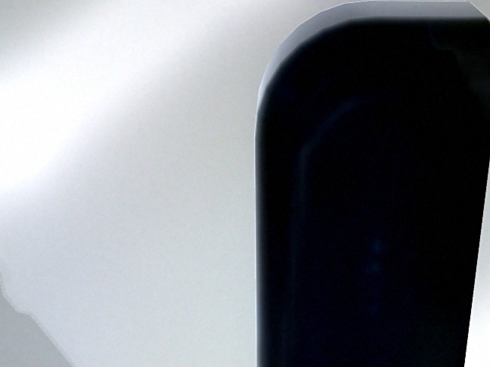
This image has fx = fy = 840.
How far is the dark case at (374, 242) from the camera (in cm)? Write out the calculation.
Physical size ≈ 3.0 cm
Endpoints: (255, 242), (479, 242)
Size in the image = 479 - 255 = 224 px
Distance = focal length × physical size / size in the image = 840 × 3.0 / 224 = 11.2 cm
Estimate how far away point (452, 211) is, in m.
0.108
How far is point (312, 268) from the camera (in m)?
0.112
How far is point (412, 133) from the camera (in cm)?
10.4
